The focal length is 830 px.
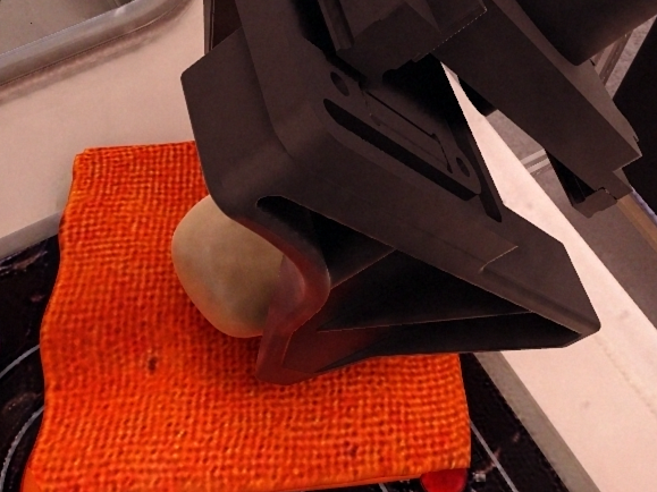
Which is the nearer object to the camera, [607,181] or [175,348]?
[607,181]

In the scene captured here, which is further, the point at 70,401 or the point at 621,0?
the point at 70,401

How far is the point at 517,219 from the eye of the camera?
6.11 inches

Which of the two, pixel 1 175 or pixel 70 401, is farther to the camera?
pixel 1 175

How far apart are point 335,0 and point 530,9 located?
38mm

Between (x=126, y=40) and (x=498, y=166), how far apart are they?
0.129 meters

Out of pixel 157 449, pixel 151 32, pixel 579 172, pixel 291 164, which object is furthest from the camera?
pixel 151 32

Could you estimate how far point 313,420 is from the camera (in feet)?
0.693

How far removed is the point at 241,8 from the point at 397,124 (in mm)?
24

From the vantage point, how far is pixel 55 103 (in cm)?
26.7

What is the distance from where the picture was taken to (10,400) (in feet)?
0.711

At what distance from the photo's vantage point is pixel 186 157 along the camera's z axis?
9.73 inches

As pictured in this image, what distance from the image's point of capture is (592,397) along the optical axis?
8.96 inches

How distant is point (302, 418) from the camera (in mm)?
211

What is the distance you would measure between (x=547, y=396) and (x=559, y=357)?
12 mm

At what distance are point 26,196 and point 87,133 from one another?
2.8 cm

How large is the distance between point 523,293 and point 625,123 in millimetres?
44

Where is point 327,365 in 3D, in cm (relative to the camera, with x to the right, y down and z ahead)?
(0.0, 2.8, 19.8)

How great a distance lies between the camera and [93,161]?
247 millimetres

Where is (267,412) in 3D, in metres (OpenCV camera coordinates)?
(-0.016, 0.042, 0.212)

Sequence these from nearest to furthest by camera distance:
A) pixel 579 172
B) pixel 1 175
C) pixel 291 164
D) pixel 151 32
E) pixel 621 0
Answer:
pixel 291 164
pixel 621 0
pixel 579 172
pixel 1 175
pixel 151 32

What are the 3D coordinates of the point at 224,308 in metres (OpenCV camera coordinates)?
(-0.025, 0.015, 0.196)

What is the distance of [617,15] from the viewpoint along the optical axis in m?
0.128
